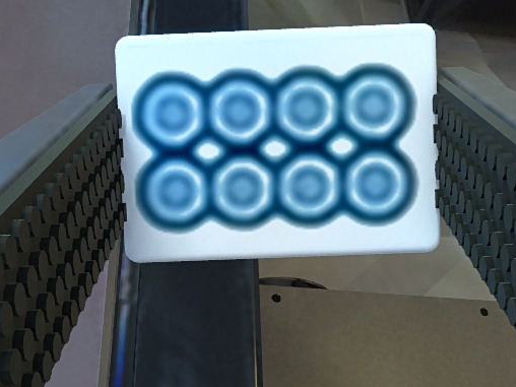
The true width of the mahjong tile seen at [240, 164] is 5 cm.
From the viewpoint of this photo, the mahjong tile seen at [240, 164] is 12 cm away.
